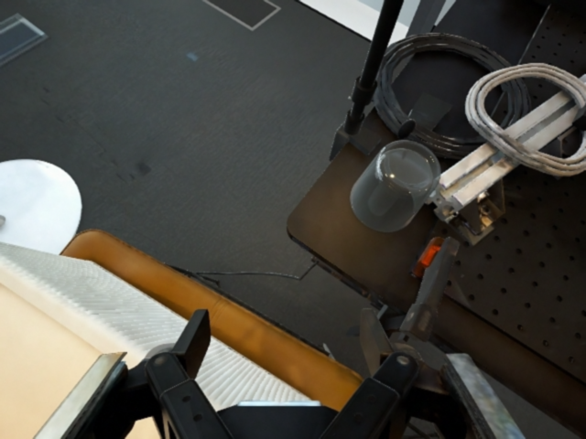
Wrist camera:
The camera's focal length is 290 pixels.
Given 0.5 m, is the clear cylindrical container seen at x=397, y=201 nearer the camera than that?
yes

Depth to the grey cable coil seen at x=502, y=143, please. (Unit: meters) A rough figure will do.
0.30

Give me the range from the camera to the surface at x=330, y=389. (Unit: meters) A rough figure will do.
0.34

Where along the depth axis is the surface at x=216, y=283, counting from the camera in meters? A rough figure will do.
1.07

So how far is the surface at x=236, y=416 from the grey cable coil seen at x=502, y=143 in meters? A rough figure will do.
0.34

